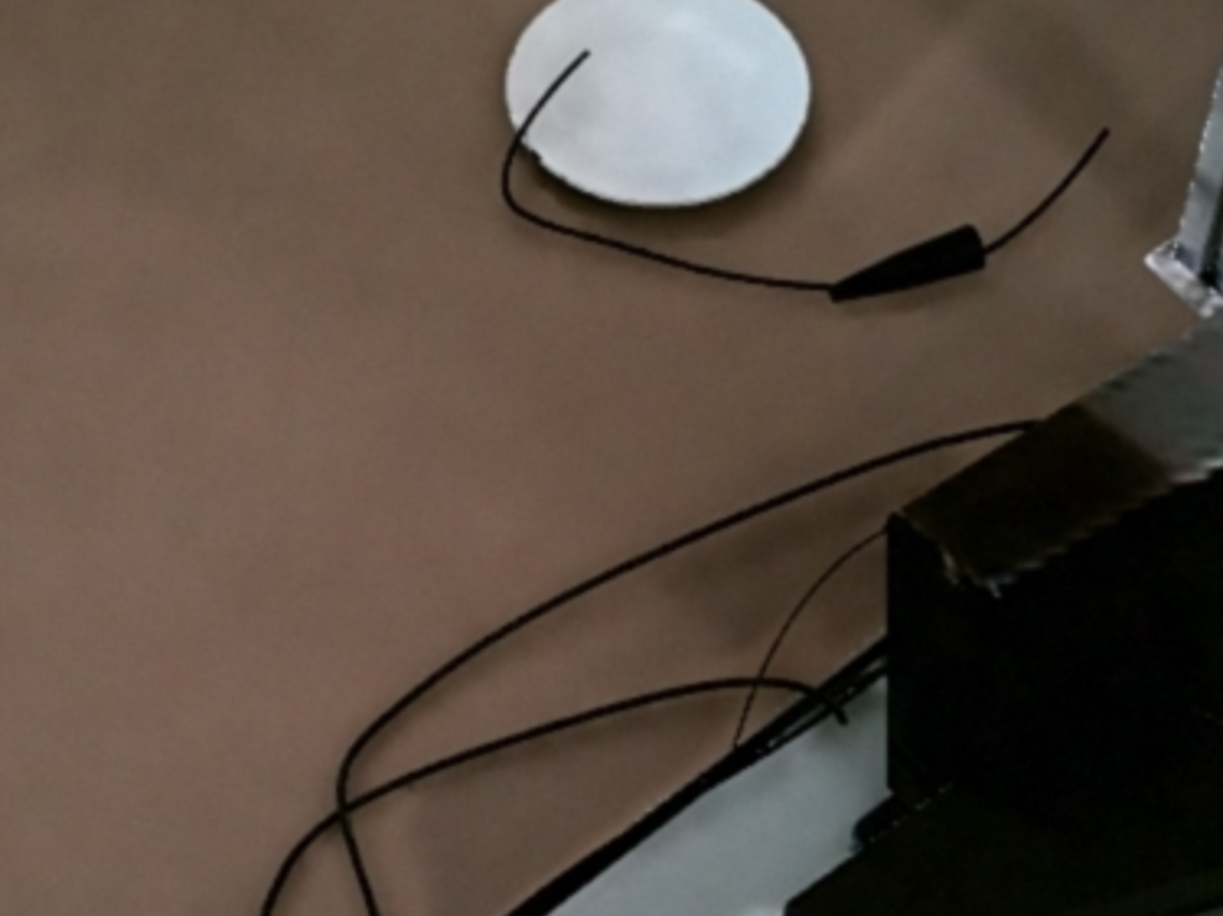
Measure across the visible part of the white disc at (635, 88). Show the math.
Physical size ≈ 13.9 cm
Endpoints: (506, 88), (807, 88)
Size in pixels = 807 - 506 = 301 px
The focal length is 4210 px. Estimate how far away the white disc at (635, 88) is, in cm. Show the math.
Depth = focal length × physical size / size in pixels = 4210 × 13.9 / 301 = 194.4 cm
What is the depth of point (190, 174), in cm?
194.8
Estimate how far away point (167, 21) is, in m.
1.997
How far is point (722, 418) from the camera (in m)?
1.864
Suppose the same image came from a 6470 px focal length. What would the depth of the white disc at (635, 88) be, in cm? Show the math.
Depth = focal length × physical size / size in pixels = 6470 × 13.9 / 301 = 298.8 cm
